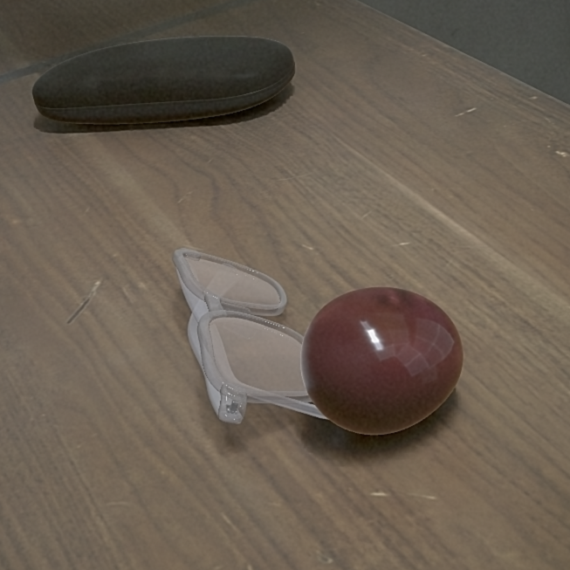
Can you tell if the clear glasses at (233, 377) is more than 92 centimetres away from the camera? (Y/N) N.
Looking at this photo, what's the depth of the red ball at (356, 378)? 50.1 centimetres.
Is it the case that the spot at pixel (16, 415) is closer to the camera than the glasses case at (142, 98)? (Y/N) Y.
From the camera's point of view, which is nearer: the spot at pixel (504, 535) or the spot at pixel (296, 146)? The spot at pixel (504, 535).
